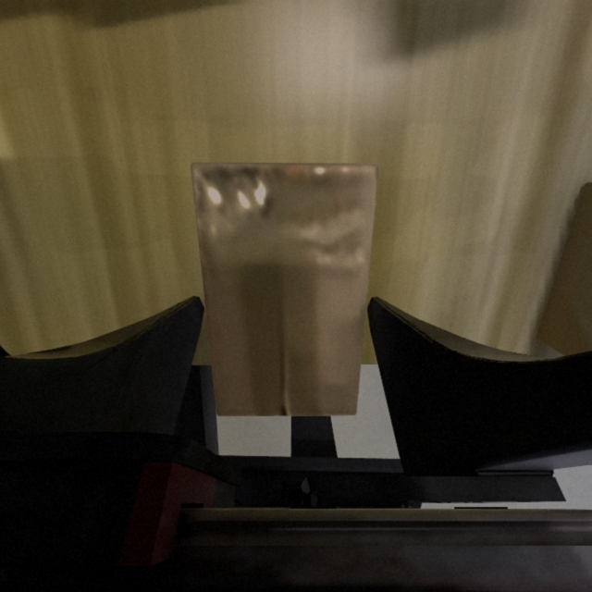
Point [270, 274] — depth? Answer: 14.6 cm
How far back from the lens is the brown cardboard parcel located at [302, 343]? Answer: 16.0 cm
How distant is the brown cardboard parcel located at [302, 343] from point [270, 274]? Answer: 4.2 cm
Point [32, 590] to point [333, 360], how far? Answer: 14.3 cm
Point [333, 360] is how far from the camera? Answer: 16.3 cm
